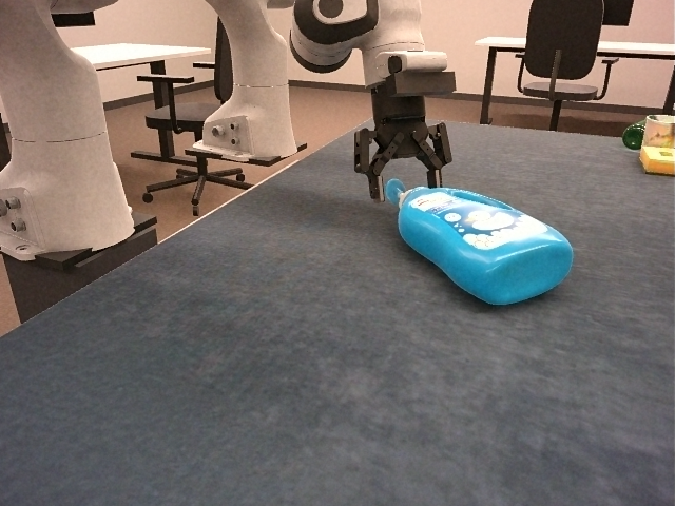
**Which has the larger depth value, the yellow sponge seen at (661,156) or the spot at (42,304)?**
yellow sponge seen at (661,156)

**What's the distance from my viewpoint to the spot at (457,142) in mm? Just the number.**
1281

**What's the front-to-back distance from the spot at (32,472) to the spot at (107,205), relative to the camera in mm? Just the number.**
328

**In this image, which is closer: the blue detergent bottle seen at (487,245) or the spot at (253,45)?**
blue detergent bottle seen at (487,245)

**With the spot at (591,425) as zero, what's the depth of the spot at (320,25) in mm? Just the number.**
273

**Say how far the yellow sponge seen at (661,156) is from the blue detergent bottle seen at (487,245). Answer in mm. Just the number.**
704

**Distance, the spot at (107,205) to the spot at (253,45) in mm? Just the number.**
479

